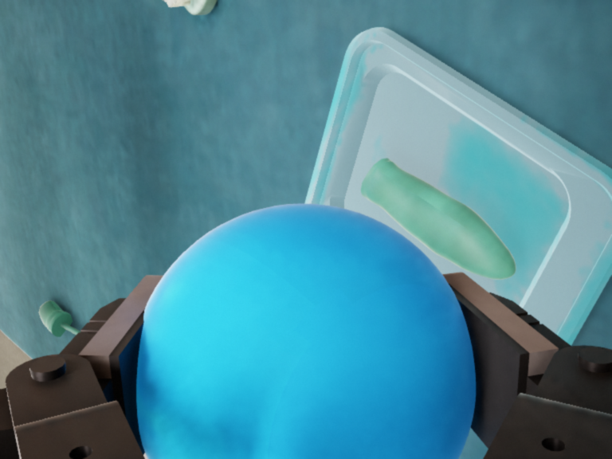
**Question:** I want to know how far point (169, 49) is from the camera. Give it in centimetres. Leave out the unit.
**Answer:** 44.4

**Question:** Point (248, 300) and point (399, 170): which one is nearer to the camera?
**Answer:** point (248, 300)

**Question:** Which is nearer to the camera, would you say: point (488, 74) or point (248, 229)?
**Answer:** point (248, 229)

**Question:** So how far away from us is point (77, 228) in this picture in centimetres? Leave out the unit.
**Answer:** 61.1

**Question:** Estimate the distance from the camera to point (287, 182). Give it in centimetres. Leave out the unit.
**Answer:** 38.7

